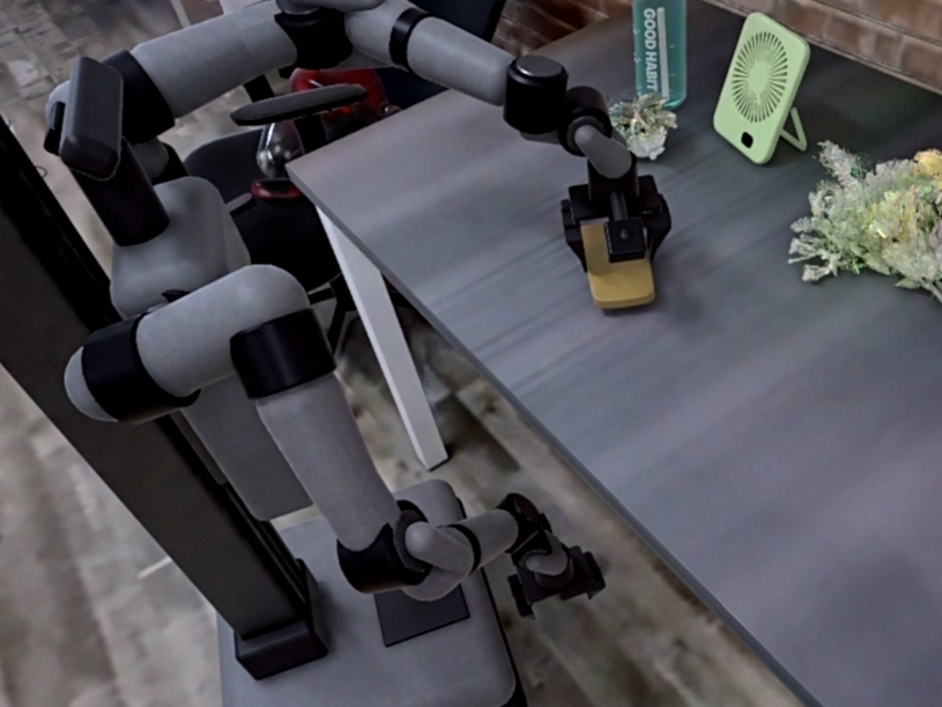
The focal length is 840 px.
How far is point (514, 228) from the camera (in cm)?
115.7
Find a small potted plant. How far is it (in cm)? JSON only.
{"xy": [637, 130], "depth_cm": 117.8}
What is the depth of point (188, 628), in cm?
170.8
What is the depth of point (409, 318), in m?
2.24
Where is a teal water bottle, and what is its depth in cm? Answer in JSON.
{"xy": [655, 8], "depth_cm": 117.7}
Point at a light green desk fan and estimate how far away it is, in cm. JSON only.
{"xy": [769, 100], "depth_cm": 113.2}
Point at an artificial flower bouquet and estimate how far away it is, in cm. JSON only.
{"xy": [910, 181], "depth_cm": 99.1}
